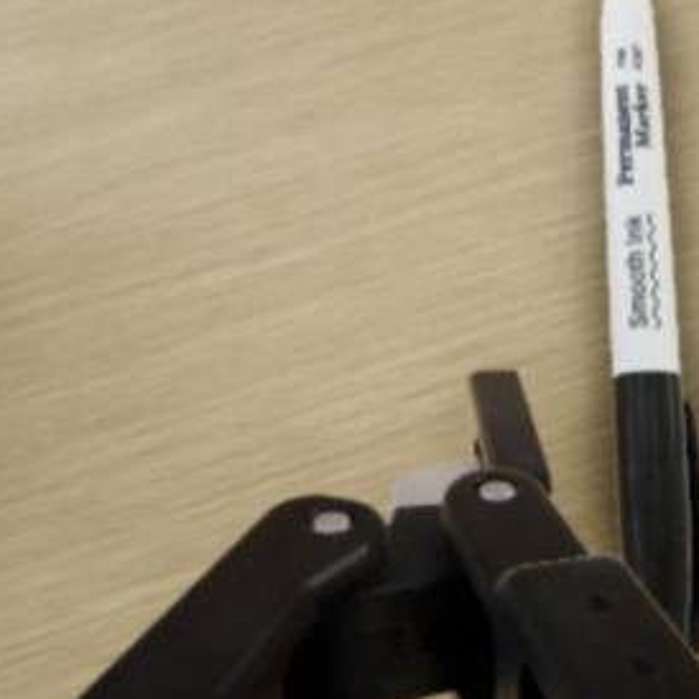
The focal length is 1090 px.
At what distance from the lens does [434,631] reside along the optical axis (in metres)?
0.120

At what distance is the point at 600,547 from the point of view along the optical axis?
201mm

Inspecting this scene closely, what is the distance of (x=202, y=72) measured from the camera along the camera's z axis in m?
0.233

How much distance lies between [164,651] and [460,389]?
12.0 cm

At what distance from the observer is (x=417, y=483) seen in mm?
137

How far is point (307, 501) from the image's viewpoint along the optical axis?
123 millimetres

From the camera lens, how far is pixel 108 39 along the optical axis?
0.237m

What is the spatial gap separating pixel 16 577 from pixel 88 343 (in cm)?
4.7

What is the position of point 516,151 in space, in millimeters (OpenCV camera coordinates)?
(35, -41, 222)

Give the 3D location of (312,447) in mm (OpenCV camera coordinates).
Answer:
(-7, 19, 211)

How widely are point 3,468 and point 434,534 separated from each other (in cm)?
11.8

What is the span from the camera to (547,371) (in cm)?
21.0

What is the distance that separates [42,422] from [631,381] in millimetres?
113

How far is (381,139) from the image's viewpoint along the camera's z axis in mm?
226
